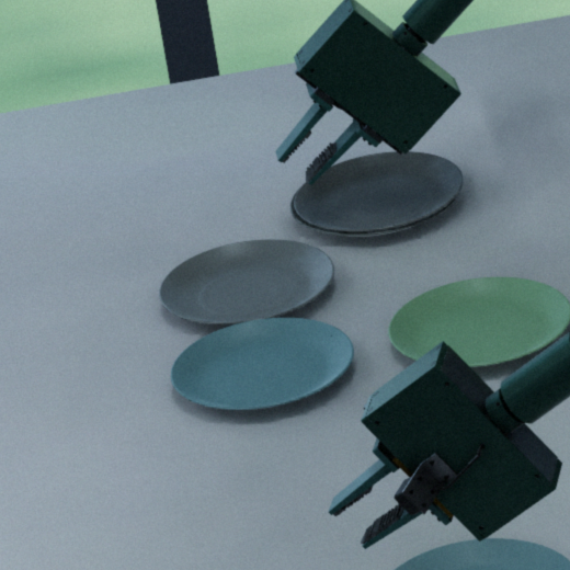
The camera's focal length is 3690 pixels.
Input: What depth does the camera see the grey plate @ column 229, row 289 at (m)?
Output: 3.83 m.
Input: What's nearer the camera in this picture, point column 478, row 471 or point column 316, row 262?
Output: Point column 478, row 471.
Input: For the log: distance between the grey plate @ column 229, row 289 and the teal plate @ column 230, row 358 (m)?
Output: 0.15 m.
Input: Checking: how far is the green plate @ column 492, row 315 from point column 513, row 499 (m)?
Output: 0.61 m.
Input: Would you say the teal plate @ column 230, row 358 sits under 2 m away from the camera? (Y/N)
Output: N.
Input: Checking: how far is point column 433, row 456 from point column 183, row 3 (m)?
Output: 2.08 m.
